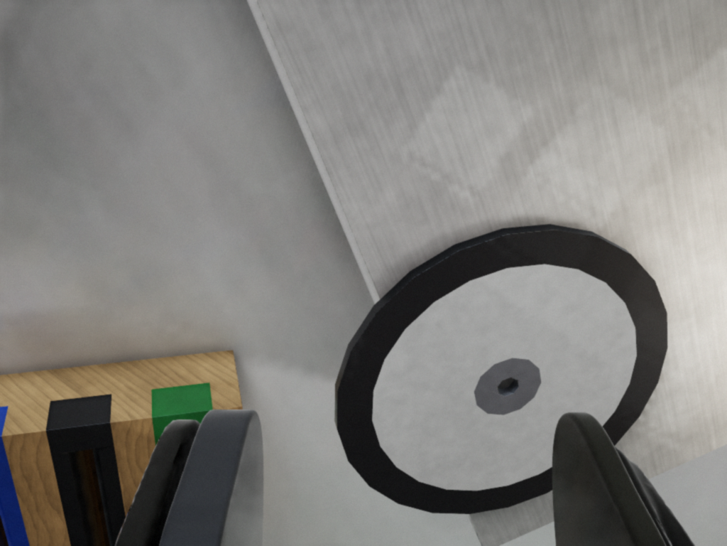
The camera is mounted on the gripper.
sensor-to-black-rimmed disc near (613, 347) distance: 272mm
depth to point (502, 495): 298mm
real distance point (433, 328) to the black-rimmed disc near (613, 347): 69mm
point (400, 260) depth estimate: 238mm
